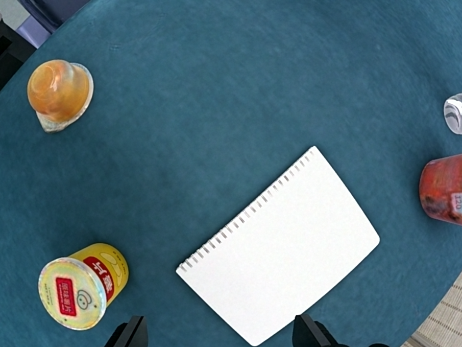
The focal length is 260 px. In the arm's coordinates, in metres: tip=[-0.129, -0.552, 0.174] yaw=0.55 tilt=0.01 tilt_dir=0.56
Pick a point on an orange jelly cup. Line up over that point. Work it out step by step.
Orange jelly cup: pixel (70, 97)
Where the gripper would land: (215, 262)
Offset right in the image ~ -0.164 m
Offset up in the image ~ 0.185 m
Image right, in the arm's axes = (cos(yaw), sin(yaw)) = (cos(0.55), sin(0.55)) = (0.853, 0.523)
Image up, in the arm's axes = (-sin(yaw), cos(yaw)) = (-0.523, 0.853)
Move = offset right * image right + offset up * image up = -0.164 * (0.853, 0.523) + 0.185 * (-0.523, 0.853) = (-0.237, 0.072) m
Target = tip + move = (-0.129, -0.552) + (-0.237, 0.072) = (-0.366, -0.480) m
Distance to move = sqrt((-0.237)**2 + 0.072**2) = 0.248 m
Lined up before moving (within 0.02 m)? 0.248 >= 0.02, so no
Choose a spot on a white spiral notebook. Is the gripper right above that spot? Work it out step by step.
White spiral notebook: pixel (236, 277)
Where the gripper would land: (215, 262)
Offset right in the image ~ 0.023 m
Offset up in the image ~ -0.019 m
Image right, in the arm's axes = (cos(yaw), sin(yaw)) = (cos(0.55), sin(0.55)) = (0.853, 0.523)
Image up, in the arm's axes = (-sin(yaw), cos(yaw)) = (-0.523, 0.853)
Move = offset right * image right + offset up * image up = 0.023 * (0.853, 0.523) + (-0.019) * (-0.523, 0.853) = (0.030, -0.004) m
Target = tip + move = (-0.129, -0.552) + (0.030, -0.004) = (-0.099, -0.556) m
Distance to move = sqrt(0.030**2 + (-0.004)**2) = 0.030 m
Lined up (within 0.02 m)? 0.030 >= 0.02, so no
